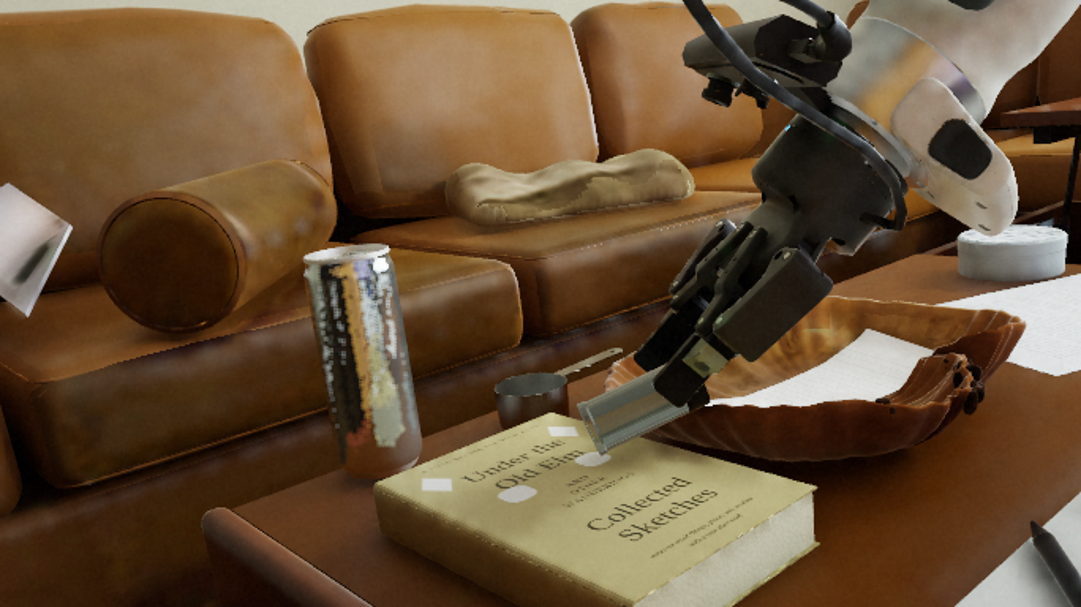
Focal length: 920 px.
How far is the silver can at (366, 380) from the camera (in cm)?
60.5
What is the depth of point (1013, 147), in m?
2.077
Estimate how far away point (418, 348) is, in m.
1.196
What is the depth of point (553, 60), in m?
1.943
